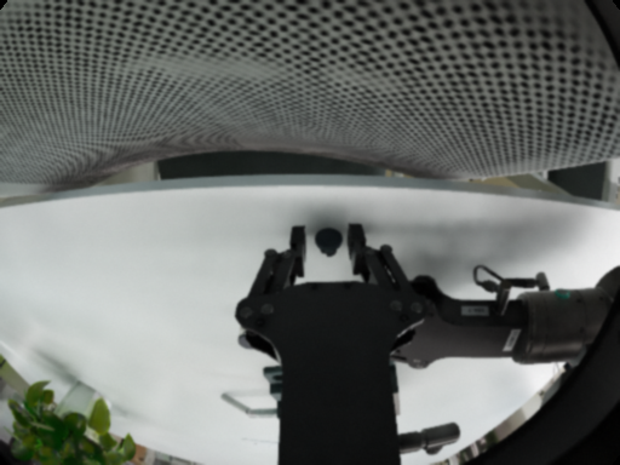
| the green potted plant near x=84, y=412 distance from lens (metres) | 0.350 |
| camera range to the bench vise near x=270, y=372 (metres) | 0.268 |
| the bench vise near x=270, y=372 to the dark rubber stopper near x=326, y=236 dist (metres) | 0.189 |
| the dark rubber stopper near x=326, y=236 depth (from camera) (metres) | 0.179 |
| true distance the green potted plant near x=84, y=412 to point x=145, y=193 (metres) | 0.640 |
| distance from camera to point x=469, y=328 (metres) | 0.148 |
| point x=145, y=193 distance from lens (metres) | 0.173 |
